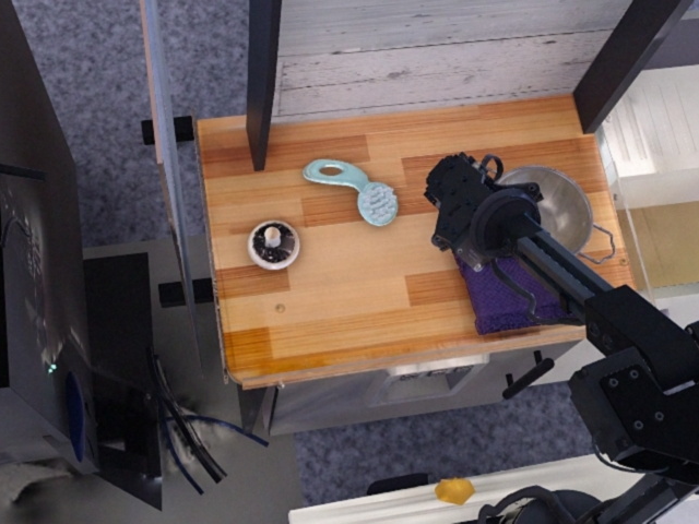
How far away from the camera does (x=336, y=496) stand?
135.8 centimetres

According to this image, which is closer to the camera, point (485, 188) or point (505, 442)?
point (485, 188)

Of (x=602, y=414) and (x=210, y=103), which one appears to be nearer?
(x=602, y=414)

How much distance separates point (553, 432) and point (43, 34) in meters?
1.024

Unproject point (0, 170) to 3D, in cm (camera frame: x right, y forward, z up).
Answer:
(-32.1, 87.2, 8.4)

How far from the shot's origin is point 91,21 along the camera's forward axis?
5.138 feet

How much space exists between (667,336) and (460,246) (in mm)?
181

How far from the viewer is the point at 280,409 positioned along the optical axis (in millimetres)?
1159

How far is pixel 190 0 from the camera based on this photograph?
5.245 ft

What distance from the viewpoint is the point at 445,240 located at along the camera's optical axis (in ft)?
2.195

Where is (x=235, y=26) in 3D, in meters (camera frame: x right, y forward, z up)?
(-0.190, 1.591, 0.393)

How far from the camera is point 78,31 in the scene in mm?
1558

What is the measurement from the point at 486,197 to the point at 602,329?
154 millimetres

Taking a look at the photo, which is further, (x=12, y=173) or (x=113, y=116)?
(x=113, y=116)

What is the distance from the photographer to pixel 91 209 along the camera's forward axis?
146.0cm

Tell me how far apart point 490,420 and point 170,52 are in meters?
0.779

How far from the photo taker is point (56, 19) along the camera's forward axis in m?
1.561
